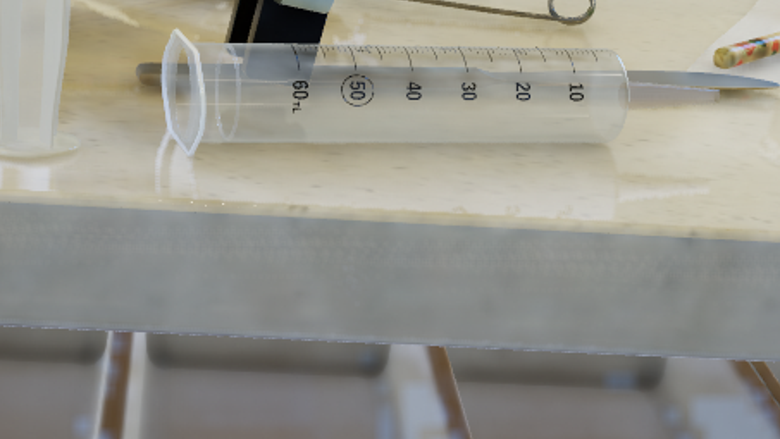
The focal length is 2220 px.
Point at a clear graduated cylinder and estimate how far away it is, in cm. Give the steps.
Location: (498, 76)
Opposite edges: (162, 92), (626, 112)
Span in pixels = sqrt((626 - 162)^2 + (112 - 92)^2) = 464 px
Actual span: about 14.3 cm
Distance = focal length * actual span / span in pixels = 2220 * 14.3 / 464 = 68.4 cm
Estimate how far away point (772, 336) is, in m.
0.63
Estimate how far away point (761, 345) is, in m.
0.63
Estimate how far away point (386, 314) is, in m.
0.61
